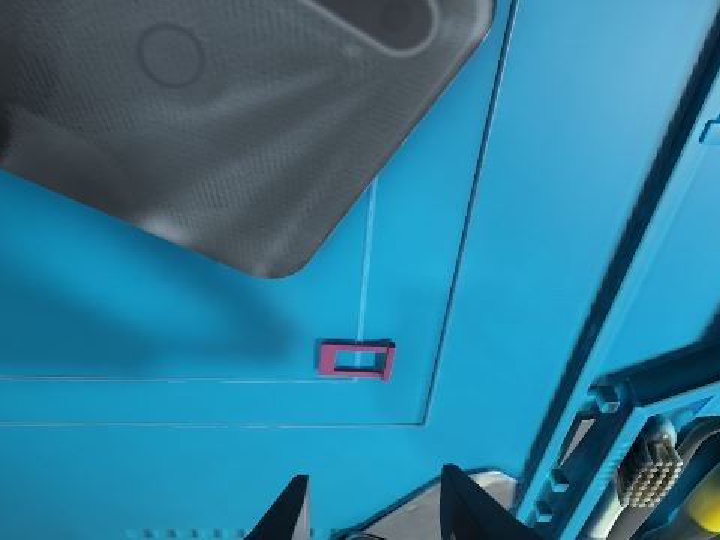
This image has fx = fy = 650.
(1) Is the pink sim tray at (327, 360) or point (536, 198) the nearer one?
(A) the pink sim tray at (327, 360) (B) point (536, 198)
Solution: B
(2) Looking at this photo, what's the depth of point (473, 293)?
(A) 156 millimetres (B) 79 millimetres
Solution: A
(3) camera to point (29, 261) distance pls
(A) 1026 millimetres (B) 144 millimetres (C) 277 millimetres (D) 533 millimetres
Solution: B
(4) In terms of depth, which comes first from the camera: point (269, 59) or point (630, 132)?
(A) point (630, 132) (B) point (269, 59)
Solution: B
